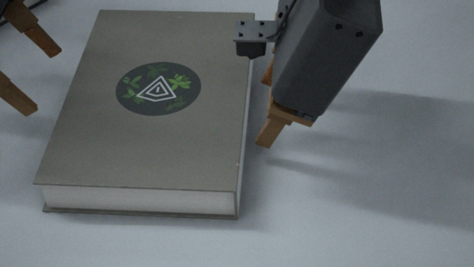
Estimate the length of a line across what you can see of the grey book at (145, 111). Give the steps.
Physical size ≈ 16.3 cm
Endpoints: (61, 108), (247, 116)
Apparent size = √((247 - 61)² + (116 - 108)²) = 186 px
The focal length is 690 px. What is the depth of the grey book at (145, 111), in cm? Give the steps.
Distance from the camera = focal length × physical size / apparent size = 690 × 16.3 / 186 = 60.5 cm
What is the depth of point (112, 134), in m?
0.58
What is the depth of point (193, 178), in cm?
53.9
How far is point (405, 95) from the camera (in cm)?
65.8
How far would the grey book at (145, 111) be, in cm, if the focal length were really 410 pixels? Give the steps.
Distance from the camera = focal length × physical size / apparent size = 410 × 16.3 / 186 = 35.9 cm
